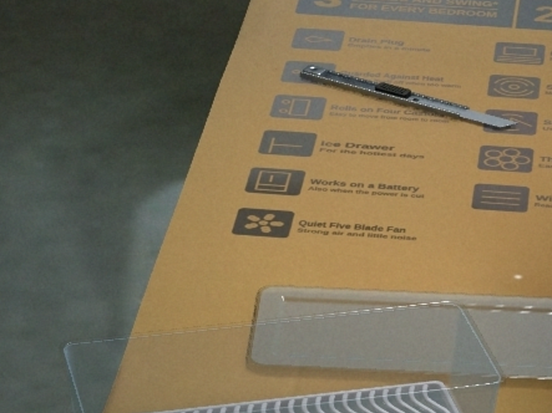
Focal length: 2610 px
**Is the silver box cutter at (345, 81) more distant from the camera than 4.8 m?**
no

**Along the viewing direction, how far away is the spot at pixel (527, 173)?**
2.14 m

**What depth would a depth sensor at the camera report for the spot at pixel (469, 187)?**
2.12 m

